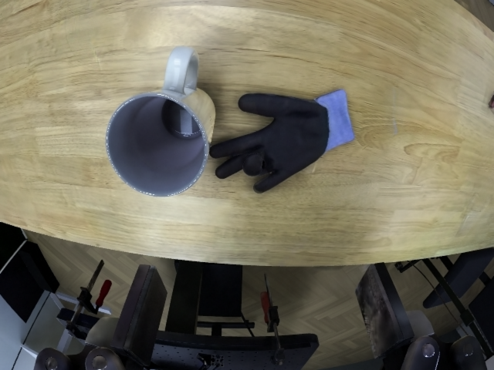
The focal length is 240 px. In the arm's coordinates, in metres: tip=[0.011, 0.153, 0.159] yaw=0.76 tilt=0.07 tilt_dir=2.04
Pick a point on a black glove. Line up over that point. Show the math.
Black glove: at (300, 148)
Going straight down, the gripper lands at: (249, 127)
Offset right in the image ≈ 0.064 m
Offset up in the image ≈ -0.022 m
Image right, in the arm's axes = (cos(yaw), sin(yaw)) = (cos(0.76), sin(0.76)) = (0.725, 0.689)
Image up, in the arm's axes = (-sin(yaw), cos(yaw)) = (-0.689, 0.725)
Move = offset right · image right + offset up · image up = 0.064 · (0.725, 0.689) + (-0.022) · (-0.689, 0.725) = (0.062, 0.028) m
Goal = tip + move = (0.011, 0.153) + (0.062, 0.028) = (0.073, 0.181) m
Distance to move = √(0.062² + 0.028²) = 0.068 m
Lined up to begin with (within 0.02 m)? 0.068 ≥ 0.02, so no
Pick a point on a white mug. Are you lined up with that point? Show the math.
White mug: at (166, 164)
Going straight down, the gripper lands at: (249, 127)
Offset right in the image ≈ -0.084 m
Offset up in the image ≈ -0.014 m
Image right, in the arm's axes = (cos(yaw), sin(yaw)) = (cos(0.76), sin(0.76)) = (0.725, 0.689)
Image up, in the arm's axes = (-sin(yaw), cos(yaw)) = (-0.689, 0.725)
Move = offset right · image right + offset up · image up = -0.084 · (0.725, 0.689) + (-0.014) · (-0.689, 0.725) = (-0.051, -0.068) m
Goal = tip + move = (0.011, 0.153) + (-0.051, -0.068) = (-0.040, 0.085) m
Distance to move = √((-0.051)² + (-0.068)²) = 0.085 m
Lined up (within 0.02 m)? 0.085 ≥ 0.02, so no
